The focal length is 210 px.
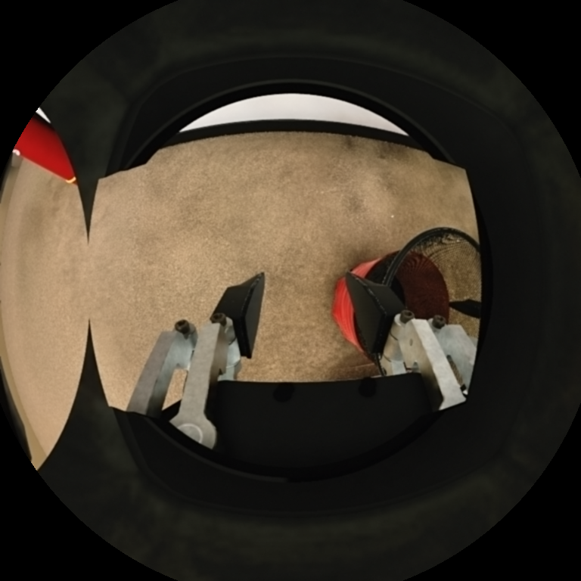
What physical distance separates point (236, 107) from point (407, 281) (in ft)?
1.87

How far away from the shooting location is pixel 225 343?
2.49 inches

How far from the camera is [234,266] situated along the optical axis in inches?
18.28

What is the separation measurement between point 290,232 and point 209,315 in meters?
0.26

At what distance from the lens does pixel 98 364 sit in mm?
444

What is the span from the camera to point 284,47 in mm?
10

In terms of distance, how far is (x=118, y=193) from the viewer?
43.9 cm

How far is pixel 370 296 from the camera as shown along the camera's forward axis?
0.09 meters

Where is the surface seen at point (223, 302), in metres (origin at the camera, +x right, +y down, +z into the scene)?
(-0.028, 0.005, 0.086)

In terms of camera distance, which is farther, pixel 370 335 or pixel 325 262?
pixel 325 262

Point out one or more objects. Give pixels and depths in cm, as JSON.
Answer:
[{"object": "trash bin", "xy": [418, 275], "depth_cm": 38.8}]

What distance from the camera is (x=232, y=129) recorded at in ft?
1.42

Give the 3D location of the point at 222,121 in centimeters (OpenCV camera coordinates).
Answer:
(-17.0, -42.1, 39.9)

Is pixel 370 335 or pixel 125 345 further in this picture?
pixel 125 345

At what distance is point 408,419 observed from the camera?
36mm

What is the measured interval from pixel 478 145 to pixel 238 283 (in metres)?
0.47

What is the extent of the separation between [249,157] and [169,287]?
1.224 ft

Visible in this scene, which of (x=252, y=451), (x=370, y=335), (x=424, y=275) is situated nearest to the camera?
(x=252, y=451)
